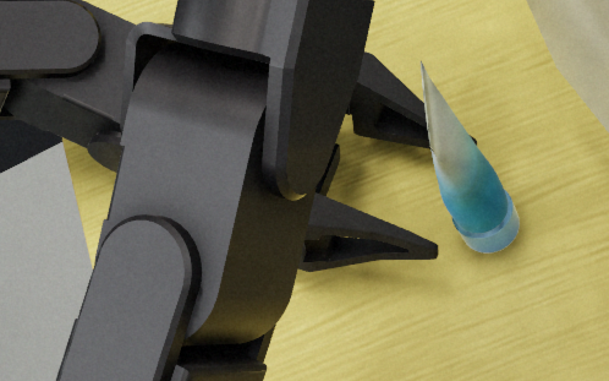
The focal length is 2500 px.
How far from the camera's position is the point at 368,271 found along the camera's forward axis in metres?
1.390

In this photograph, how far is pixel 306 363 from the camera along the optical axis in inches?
54.09

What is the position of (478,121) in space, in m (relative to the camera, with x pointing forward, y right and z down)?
(1.416, 0.098, -0.039)

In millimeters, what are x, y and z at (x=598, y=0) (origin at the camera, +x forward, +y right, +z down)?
(1011, 118, -76)

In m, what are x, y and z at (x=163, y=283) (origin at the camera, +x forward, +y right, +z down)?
(0.934, -0.053, 0.035)

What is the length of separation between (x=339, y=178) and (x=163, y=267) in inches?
19.66

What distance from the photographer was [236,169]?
3.062ft

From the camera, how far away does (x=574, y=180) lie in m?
1.377

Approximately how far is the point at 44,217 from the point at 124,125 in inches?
58.12

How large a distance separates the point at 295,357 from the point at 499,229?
133mm

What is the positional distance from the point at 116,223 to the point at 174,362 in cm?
6.0

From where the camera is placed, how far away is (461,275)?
1.370m

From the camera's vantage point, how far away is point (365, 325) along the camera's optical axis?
1374mm

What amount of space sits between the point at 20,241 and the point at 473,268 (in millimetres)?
1110

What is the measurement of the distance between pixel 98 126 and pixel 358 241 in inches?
6.10

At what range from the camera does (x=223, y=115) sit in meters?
0.938

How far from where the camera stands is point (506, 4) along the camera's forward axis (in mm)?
1449

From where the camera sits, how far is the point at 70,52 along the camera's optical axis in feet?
4.395
